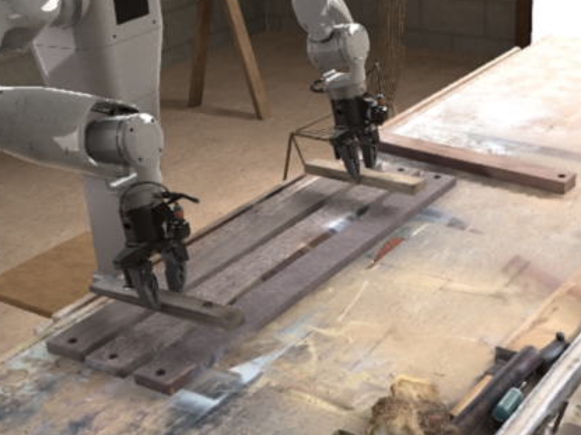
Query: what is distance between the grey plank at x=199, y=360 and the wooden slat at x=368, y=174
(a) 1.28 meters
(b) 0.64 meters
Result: b
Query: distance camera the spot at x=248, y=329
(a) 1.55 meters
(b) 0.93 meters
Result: a
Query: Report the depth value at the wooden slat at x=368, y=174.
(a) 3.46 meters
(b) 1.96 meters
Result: b
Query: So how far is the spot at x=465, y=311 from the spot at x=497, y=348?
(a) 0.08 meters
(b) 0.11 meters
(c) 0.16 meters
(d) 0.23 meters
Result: c
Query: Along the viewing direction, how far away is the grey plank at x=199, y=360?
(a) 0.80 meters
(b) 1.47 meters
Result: b
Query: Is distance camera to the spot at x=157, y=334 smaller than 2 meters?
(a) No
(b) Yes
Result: b
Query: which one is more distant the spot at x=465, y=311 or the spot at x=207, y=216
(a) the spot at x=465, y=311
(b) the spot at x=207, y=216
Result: b
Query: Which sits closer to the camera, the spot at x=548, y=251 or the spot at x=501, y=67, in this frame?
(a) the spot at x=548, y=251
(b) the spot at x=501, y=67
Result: a
